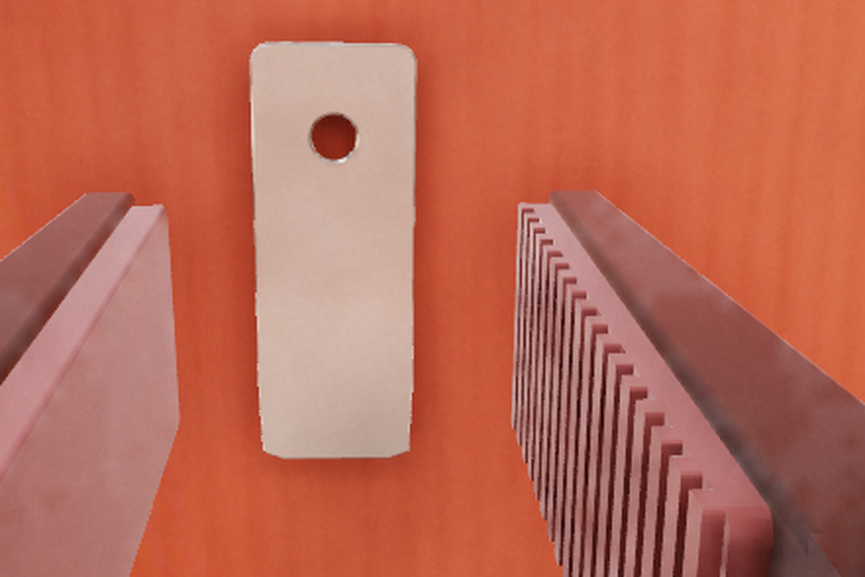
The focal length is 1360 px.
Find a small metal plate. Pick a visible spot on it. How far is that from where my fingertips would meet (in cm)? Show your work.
Where the fingertips would meet: at (344, 321), depth ≈ 12.5 cm
Small metal plate: at (346, 377), depth ≈ 15.8 cm
Ahead = object depth − fingertip depth = 15.8 − 12.5 = 3.3 cm
Right of the fingertips ≈ -0.1 cm
Down from the fingertips ≈ 0.4 cm
Distance = √(ahead² + right² + down²) = √(3.3² + (-0.1)² + 0.4²) = 3.3 cm
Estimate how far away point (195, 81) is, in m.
0.148
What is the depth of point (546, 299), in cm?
10.7
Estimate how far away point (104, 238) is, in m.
0.108
